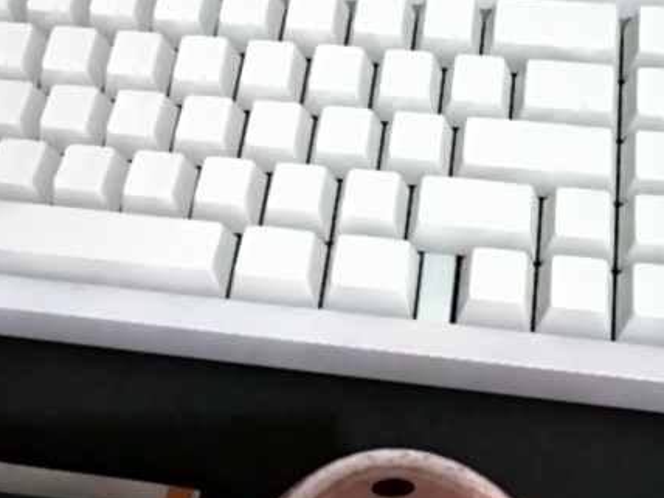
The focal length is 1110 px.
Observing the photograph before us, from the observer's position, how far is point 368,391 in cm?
28.5

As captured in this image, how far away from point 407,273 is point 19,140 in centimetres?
11.3

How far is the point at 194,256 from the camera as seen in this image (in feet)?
0.909

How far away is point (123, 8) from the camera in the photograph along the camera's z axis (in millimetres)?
315

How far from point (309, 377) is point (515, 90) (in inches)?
3.77

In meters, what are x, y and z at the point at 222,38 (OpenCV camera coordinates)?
(-0.031, -0.059, 0.309)

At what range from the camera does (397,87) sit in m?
0.297

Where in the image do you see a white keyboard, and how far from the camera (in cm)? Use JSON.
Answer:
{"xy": [30, 92], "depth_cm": 30.7}

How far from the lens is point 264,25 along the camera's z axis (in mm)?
309

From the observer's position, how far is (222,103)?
0.300 m

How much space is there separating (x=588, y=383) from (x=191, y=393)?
0.100 m

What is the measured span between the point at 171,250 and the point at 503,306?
0.083 meters

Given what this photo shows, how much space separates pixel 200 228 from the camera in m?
0.282

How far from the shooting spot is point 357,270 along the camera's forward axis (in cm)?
27.2

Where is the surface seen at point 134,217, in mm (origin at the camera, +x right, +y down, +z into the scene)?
(-51, -8, 286)
